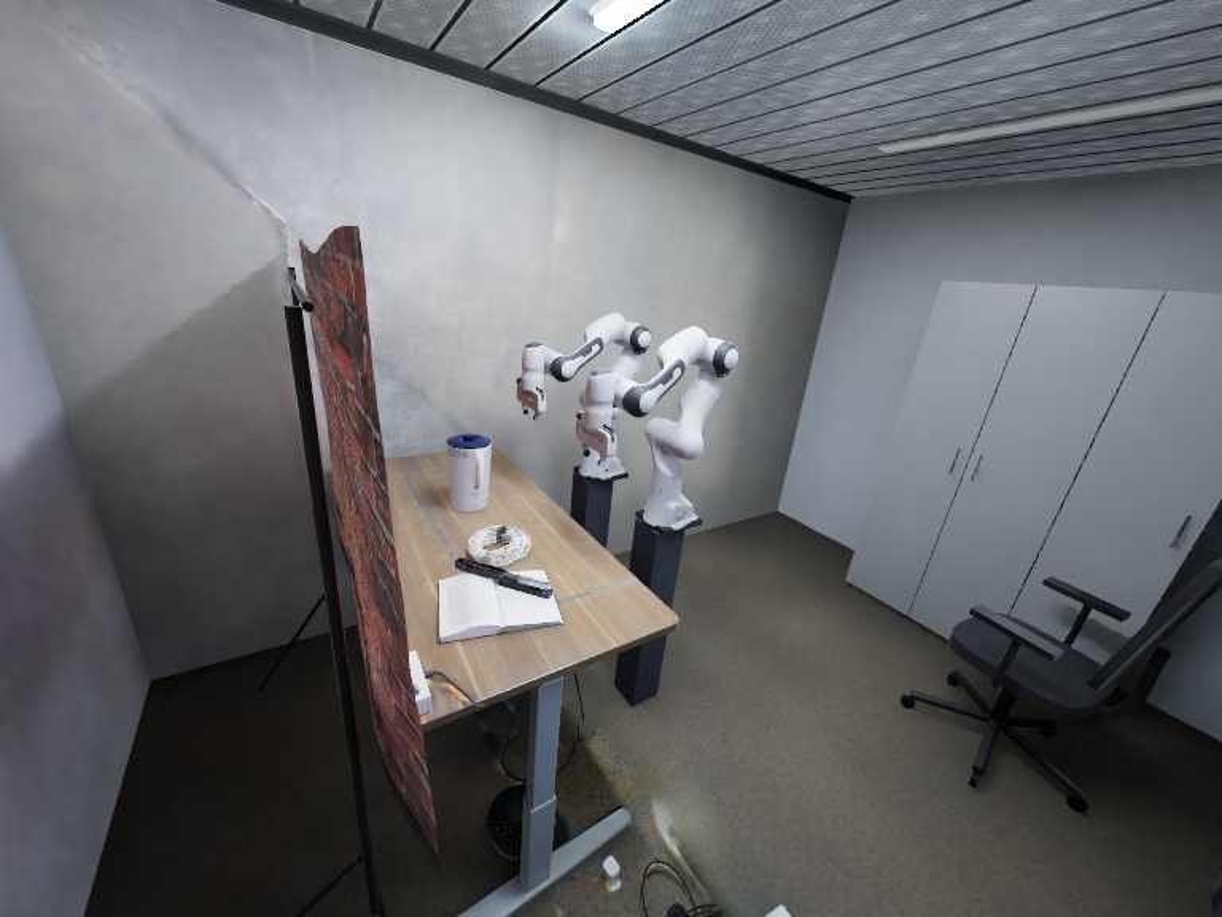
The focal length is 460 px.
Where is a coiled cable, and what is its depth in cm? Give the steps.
Position in the image: (474, 551)
Edge pixels: (472, 555), (526, 534)
Size in the image = sqrt((526 - 472)^2 + (555 - 534)^2) = 58 px
True size: about 19.6 cm
Distance from the camera = focal length * true size / size in the image = 460 * 19.6 / 58 = 155.4 cm
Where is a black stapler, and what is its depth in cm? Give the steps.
Position in the image: (508, 580)
Edge pixels: (455, 563), (551, 592)
Size in the image = sqrt((551 - 455)^2 + (592 - 563)^2) = 100 px
True size: about 28.9 cm
Distance from the camera = focal length * true size / size in the image = 460 * 28.9 / 100 = 132.9 cm
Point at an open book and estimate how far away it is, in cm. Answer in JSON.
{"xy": [468, 613], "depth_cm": 117.5}
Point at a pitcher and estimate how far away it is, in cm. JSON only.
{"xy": [467, 462], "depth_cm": 164.6}
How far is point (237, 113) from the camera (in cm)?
152.0
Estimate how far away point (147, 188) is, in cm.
146.9
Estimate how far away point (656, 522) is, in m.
1.745
